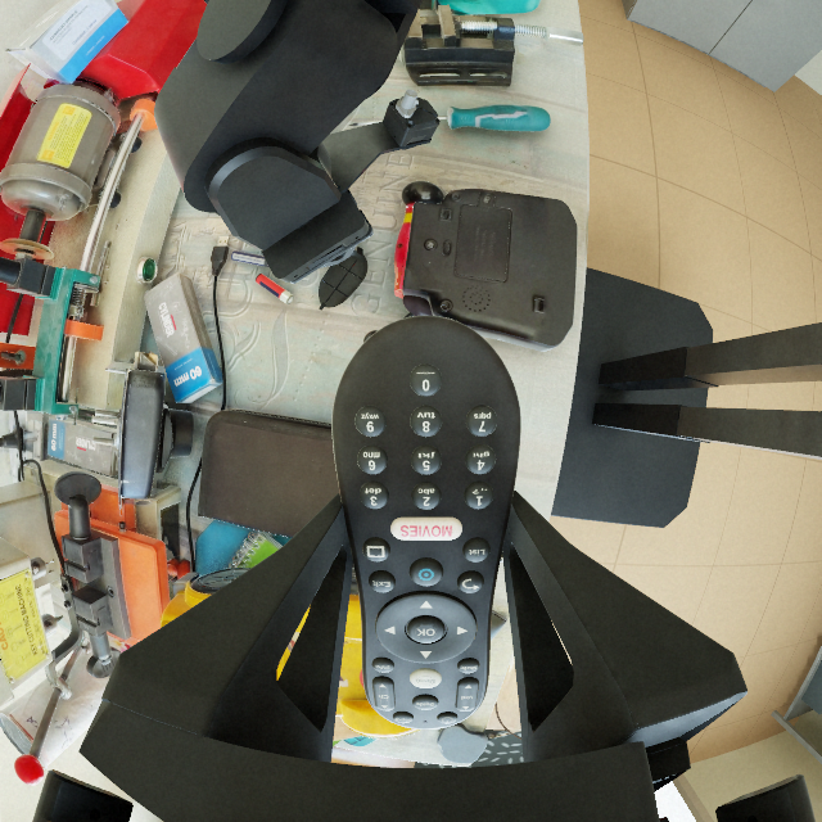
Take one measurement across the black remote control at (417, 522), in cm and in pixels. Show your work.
Actual span: about 4.1 cm
Edges: (345, 522), (508, 522)
Span in pixels = 508 - 345 = 163 px
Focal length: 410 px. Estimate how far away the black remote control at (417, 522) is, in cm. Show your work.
Distance from the camera = focal length * actual span / span in pixels = 410 * 4.1 / 163 = 10.3 cm
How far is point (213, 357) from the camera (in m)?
0.359
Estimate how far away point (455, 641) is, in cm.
10.7
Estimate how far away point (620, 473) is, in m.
0.889
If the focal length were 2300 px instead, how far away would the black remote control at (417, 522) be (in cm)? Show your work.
Distance from the camera = focal length * actual span / span in pixels = 2300 * 4.1 / 163 = 57.9 cm
